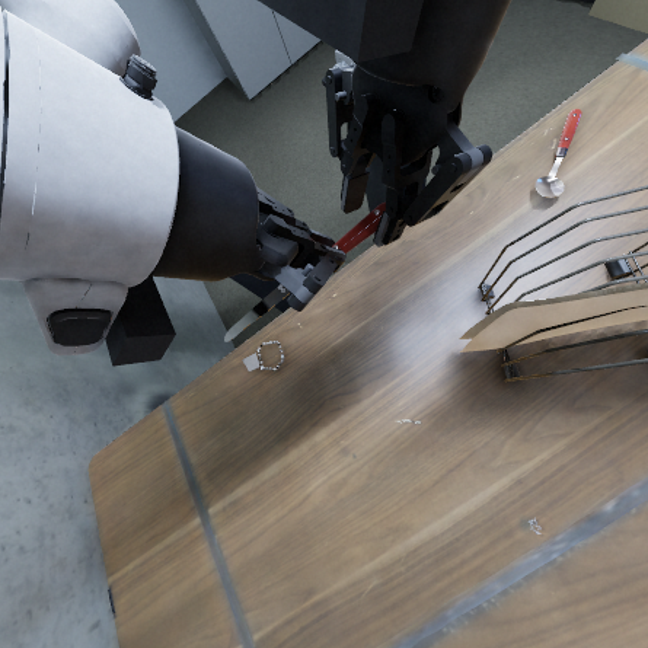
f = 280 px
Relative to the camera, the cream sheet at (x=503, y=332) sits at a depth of 29.5 centimetres.
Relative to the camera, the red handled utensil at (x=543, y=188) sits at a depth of 45.2 centimetres.
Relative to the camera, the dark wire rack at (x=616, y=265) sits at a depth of 39.7 centimetres.
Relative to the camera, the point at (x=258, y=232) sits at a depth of 16.4 centimetres.
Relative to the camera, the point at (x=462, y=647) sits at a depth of 37.3 centimetres.
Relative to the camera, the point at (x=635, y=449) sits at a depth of 36.8 centimetres.
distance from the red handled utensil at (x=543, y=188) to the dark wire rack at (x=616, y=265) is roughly 15.6 centimetres
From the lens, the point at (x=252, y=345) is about 54.0 centimetres away.
